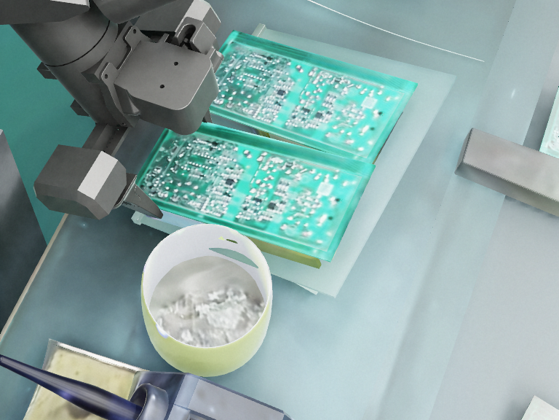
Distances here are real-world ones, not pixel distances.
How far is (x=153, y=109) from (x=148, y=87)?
0.014m

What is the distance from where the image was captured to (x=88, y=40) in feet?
2.146

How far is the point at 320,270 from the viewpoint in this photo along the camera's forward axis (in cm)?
75.0

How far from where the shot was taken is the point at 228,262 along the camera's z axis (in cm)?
79.9

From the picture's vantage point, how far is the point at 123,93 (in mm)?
670

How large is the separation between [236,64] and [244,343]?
0.254 meters

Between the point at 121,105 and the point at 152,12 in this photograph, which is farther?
the point at 152,12

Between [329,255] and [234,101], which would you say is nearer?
[329,255]

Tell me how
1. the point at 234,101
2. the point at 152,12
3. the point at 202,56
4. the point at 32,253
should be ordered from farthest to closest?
the point at 32,253
the point at 234,101
the point at 152,12
the point at 202,56

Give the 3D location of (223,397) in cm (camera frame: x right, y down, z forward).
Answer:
(-4.0, 13.2, 70.1)

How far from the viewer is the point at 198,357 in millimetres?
715

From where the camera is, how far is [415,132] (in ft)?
2.605

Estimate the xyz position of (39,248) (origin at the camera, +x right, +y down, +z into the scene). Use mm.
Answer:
(-268, 43, 1113)

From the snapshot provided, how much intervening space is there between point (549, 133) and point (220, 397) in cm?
38.7

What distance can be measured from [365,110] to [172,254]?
18.8 centimetres

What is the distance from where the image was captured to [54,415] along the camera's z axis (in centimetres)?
74.5

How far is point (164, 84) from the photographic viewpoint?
2.180 ft
